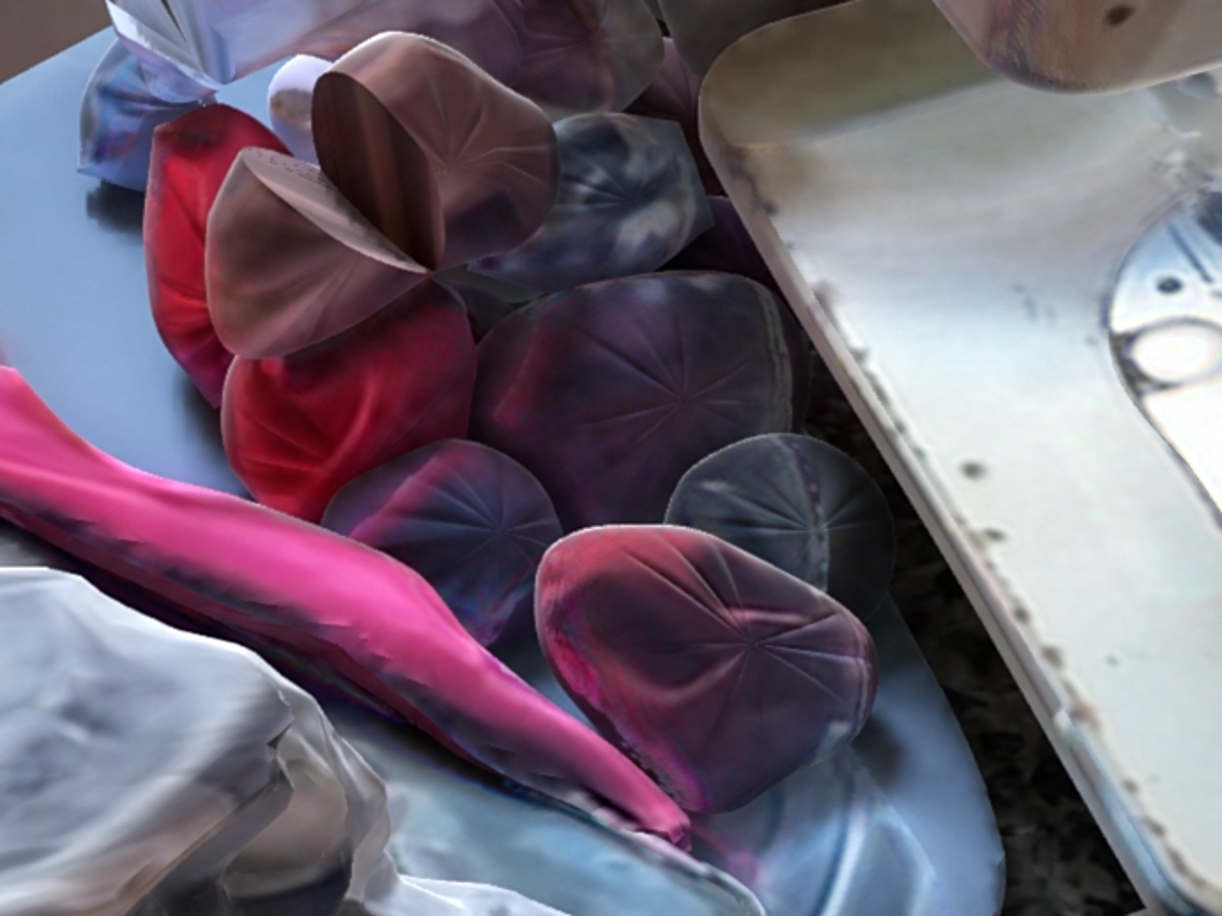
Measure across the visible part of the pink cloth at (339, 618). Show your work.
Physical span ≈ 1.6 cm
Edge pixels: (319, 657), (376, 550)
Span in pixels = sqrt((376 - 319)^2 + (657 - 550)^2) = 121 px
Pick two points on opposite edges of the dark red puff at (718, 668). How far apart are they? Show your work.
Physical span ≈ 4.3 cm
Edge pixels: (571, 534), (820, 760)
Span in pixels = sqrt((820 - 571)^2 + (760 - 534)^2) = 336 px
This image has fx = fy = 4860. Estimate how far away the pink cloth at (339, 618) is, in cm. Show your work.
Depth = focal length * physical span / span in pixels = 4860 * 1.6 / 121 = 64.3 cm
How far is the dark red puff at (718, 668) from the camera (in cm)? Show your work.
Depth = focal length * physical span / span in pixels = 4860 * 4.3 / 336 = 62.2 cm
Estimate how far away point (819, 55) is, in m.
0.663
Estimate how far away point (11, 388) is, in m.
0.664
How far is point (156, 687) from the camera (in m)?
0.462
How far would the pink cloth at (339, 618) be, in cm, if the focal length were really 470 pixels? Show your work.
Depth = focal length * physical span / span in pixels = 470 * 1.6 / 121 = 6.2 cm
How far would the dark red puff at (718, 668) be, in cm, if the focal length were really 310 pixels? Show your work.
Depth = focal length * physical span / span in pixels = 310 * 4.3 / 336 = 4.0 cm
